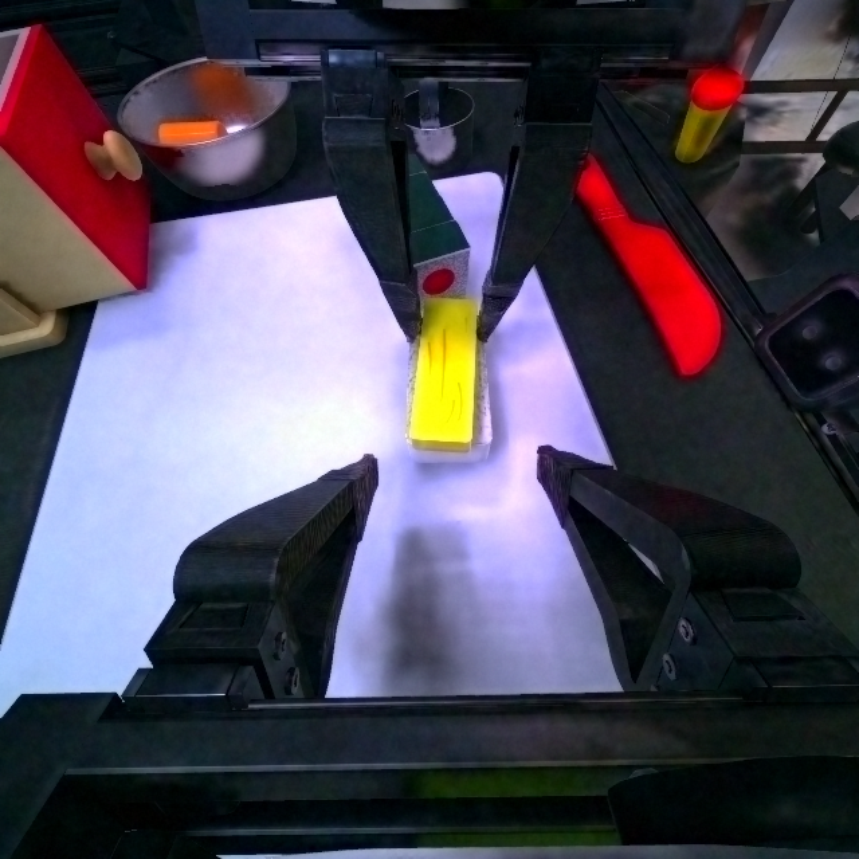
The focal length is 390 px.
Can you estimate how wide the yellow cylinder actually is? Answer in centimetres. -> 4.8cm
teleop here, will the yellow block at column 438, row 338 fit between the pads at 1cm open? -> No
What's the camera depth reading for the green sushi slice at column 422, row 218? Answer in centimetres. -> 21.2cm
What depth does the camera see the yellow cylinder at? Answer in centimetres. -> 48.9cm
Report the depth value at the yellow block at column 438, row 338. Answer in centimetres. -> 17.6cm
